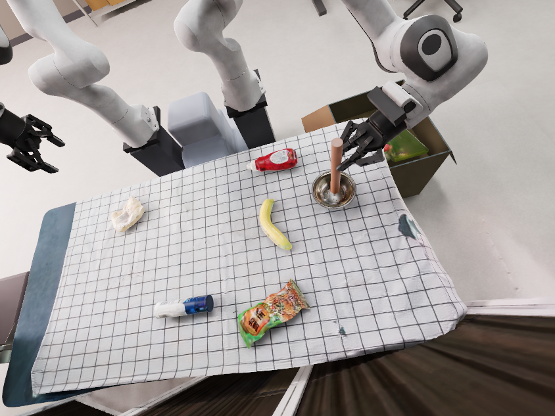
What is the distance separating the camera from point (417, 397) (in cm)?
34.3

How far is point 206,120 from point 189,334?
2.726 ft

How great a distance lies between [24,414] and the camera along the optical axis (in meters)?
1.098

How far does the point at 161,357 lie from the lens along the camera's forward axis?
0.709m

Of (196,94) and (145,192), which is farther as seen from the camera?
(196,94)

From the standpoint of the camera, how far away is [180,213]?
2.900 ft

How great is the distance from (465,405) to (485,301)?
1.708 ft

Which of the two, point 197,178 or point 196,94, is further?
point 196,94

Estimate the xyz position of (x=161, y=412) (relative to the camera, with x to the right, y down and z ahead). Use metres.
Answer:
(-0.334, 0.580, 0.682)

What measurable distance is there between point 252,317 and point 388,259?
16.05 inches

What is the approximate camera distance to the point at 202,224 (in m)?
0.853

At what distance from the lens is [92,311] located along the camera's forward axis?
0.809 metres

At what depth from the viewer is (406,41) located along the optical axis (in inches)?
18.18

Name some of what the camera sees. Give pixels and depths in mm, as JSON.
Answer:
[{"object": "reddish-brown rod", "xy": [337, 159], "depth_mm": 586}, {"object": "yellow banana", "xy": [273, 232], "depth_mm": 762}, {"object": "red bottle", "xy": [271, 161], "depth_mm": 838}]

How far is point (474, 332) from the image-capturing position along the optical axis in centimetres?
52.2

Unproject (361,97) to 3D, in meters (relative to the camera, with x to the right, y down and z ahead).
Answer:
(0.442, -0.591, 1.319)

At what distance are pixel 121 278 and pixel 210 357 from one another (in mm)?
428
